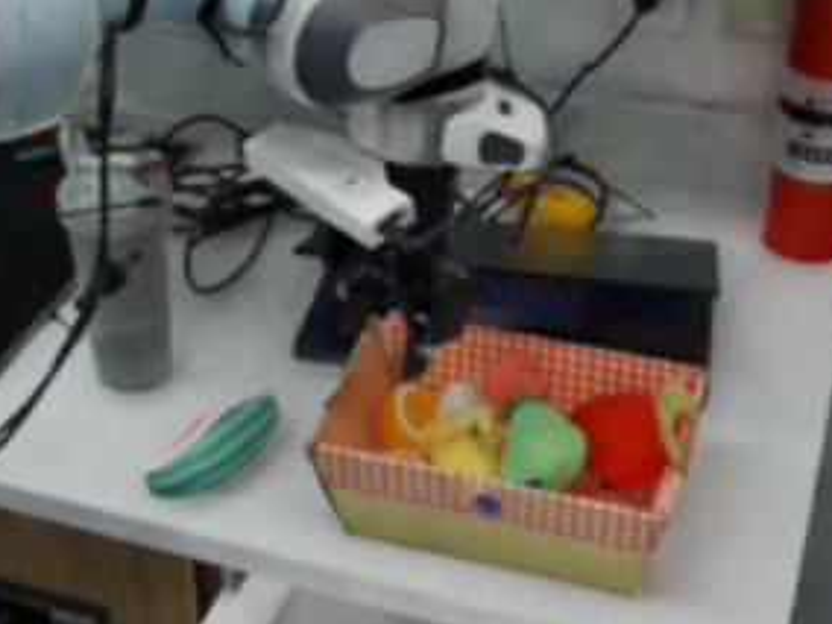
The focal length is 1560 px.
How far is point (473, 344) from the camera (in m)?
1.25
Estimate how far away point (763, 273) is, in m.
1.46
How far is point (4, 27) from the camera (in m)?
0.76
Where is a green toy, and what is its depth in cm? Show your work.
Pixel: (531, 446)
Edge pixels: (503, 437), (585, 455)
Span in the image = √((585 − 503)² + (455 − 437)²) = 84 px
Real span ≈ 6.0 cm
Depth = focal length × real span / span in the image = 1560 × 6.0 / 84 = 111.4 cm
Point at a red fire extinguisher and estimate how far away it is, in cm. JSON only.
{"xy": [824, 109], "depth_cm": 138.3}
